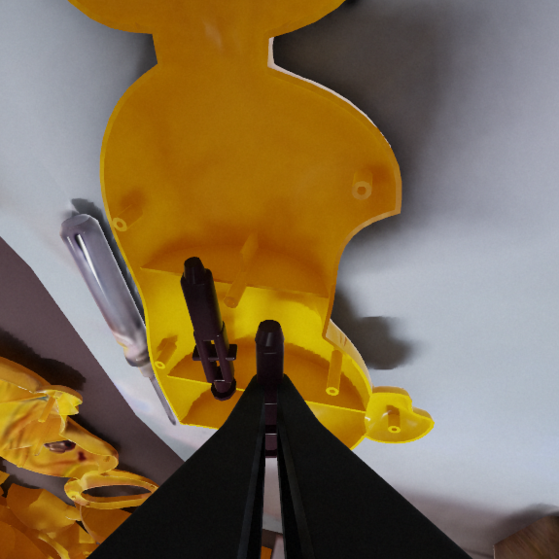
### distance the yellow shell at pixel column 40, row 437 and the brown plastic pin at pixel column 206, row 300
0.244 metres

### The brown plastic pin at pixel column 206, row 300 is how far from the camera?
0.106 metres

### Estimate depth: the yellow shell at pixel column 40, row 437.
0.260 metres

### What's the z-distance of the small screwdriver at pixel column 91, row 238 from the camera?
0.130 metres

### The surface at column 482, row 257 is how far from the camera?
0.109 metres

